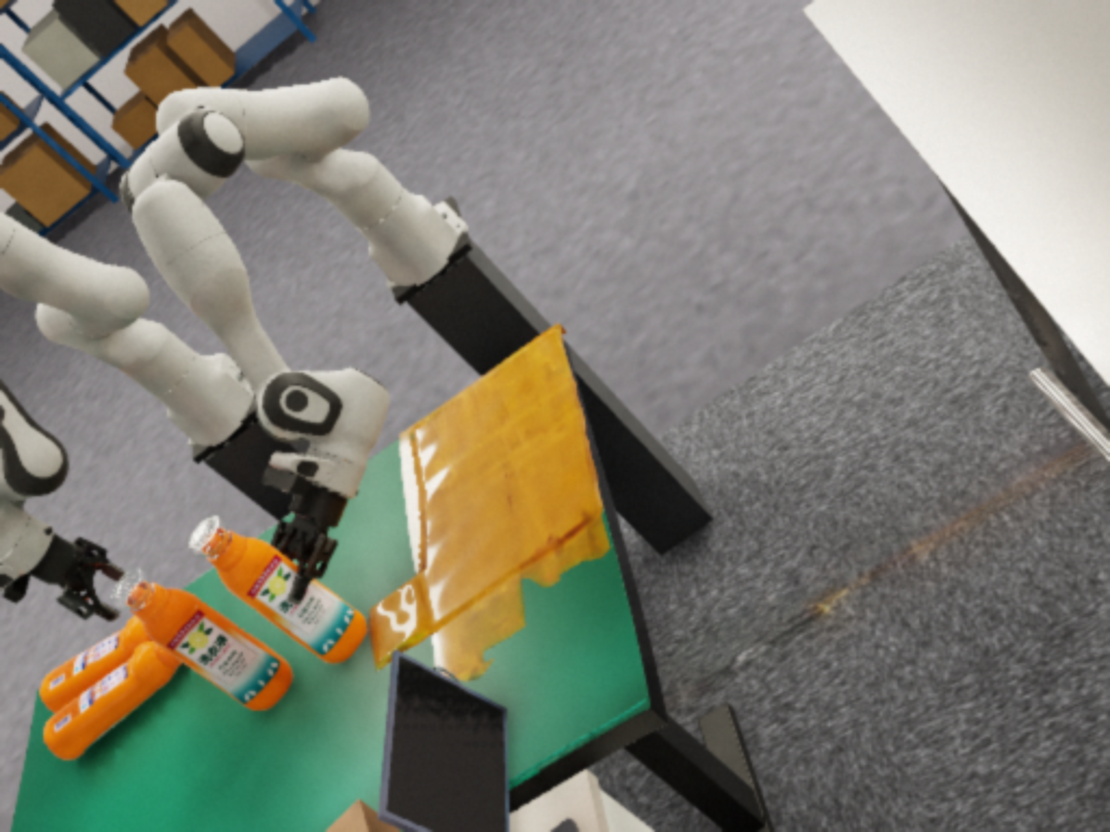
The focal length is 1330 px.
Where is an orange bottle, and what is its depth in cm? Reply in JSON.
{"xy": [239, 666], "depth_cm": 194.9}
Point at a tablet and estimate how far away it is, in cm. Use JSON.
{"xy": [458, 750], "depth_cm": 160.7}
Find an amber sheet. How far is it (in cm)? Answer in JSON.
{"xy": [510, 440], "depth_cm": 205.7}
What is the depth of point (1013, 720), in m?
2.150
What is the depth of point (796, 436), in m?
2.857
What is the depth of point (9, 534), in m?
2.073
